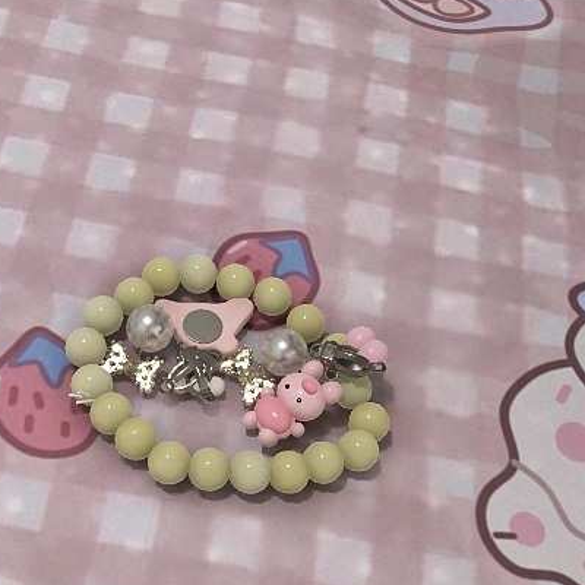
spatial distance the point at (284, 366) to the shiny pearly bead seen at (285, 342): 0.6 centimetres
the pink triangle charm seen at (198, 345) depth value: 27.1 centimetres
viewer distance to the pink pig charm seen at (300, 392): 25.9 centimetres
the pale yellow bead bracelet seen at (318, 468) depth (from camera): 25.4 centimetres
